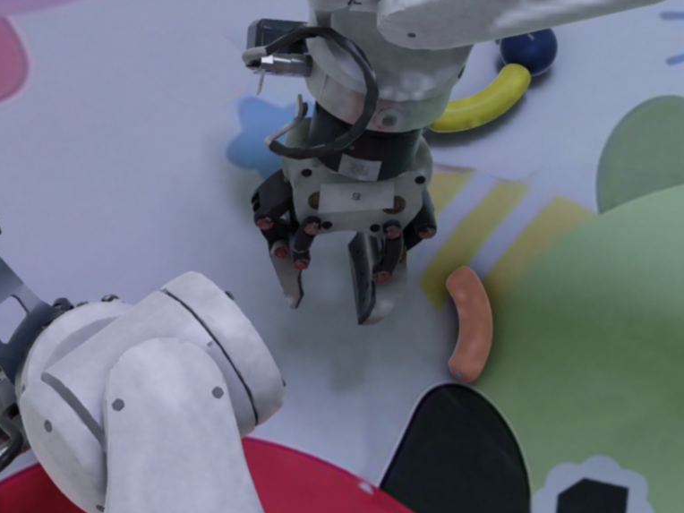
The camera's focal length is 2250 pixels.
Estimate the distance from the camera to the pink curved stick at pixel (476, 301). Use inches.
approximately 50.9 inches

Tell me: the point at (20, 290) or the point at (511, 60), which is nearer the camera?
the point at (20, 290)

Tell me the distance from the camera to the point at (19, 395). Use inches.
approximately 42.1 inches

